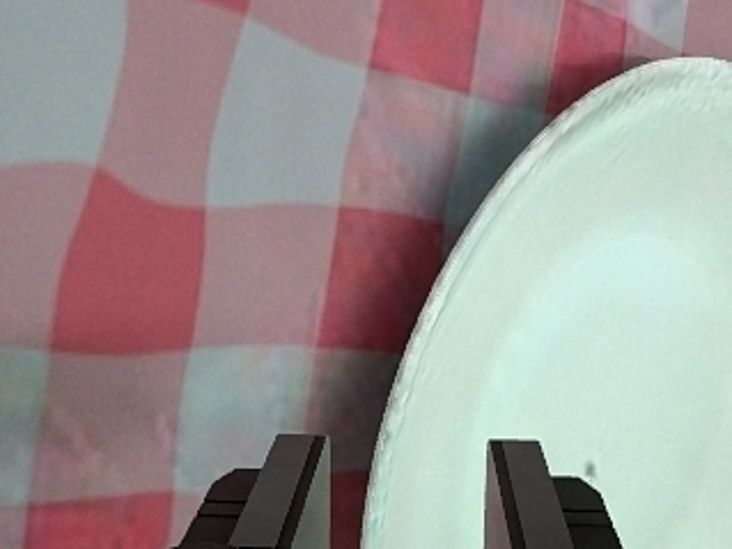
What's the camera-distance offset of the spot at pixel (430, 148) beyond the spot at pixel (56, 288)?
5.2 cm
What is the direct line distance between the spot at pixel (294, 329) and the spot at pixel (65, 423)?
5.3 cm
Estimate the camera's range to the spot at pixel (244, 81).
22.5 cm
